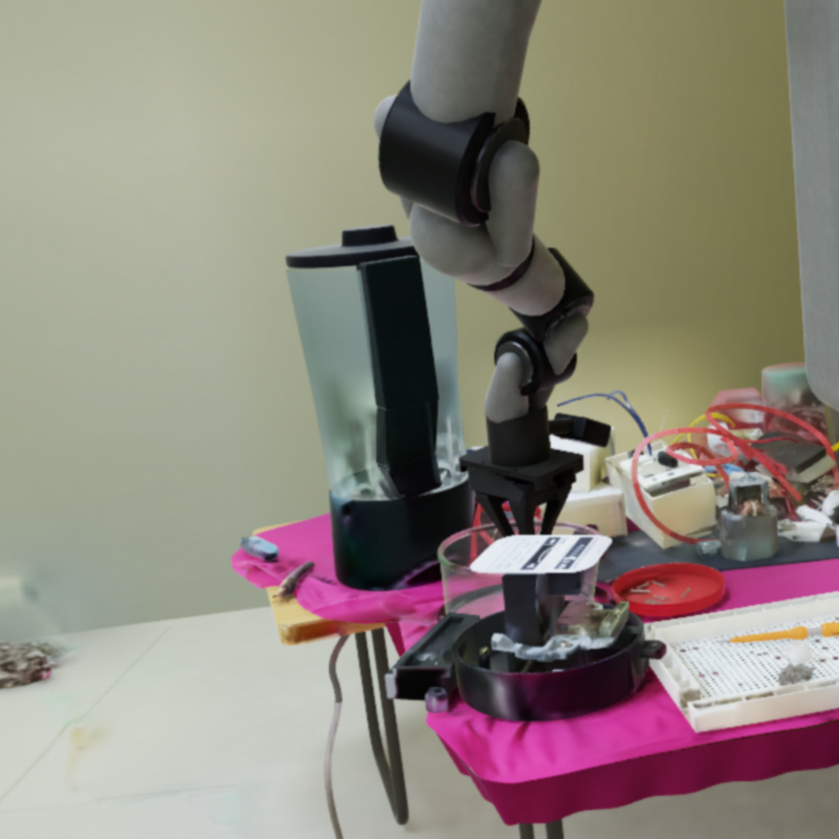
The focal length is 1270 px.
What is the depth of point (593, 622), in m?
1.020
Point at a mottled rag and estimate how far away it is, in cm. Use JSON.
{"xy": [30, 663], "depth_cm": 198.1}
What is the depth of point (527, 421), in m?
1.128
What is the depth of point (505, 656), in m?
1.085
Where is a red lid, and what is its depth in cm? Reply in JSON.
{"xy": [699, 595], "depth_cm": 118.6}
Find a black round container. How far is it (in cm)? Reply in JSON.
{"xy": [561, 677], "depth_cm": 95.7}
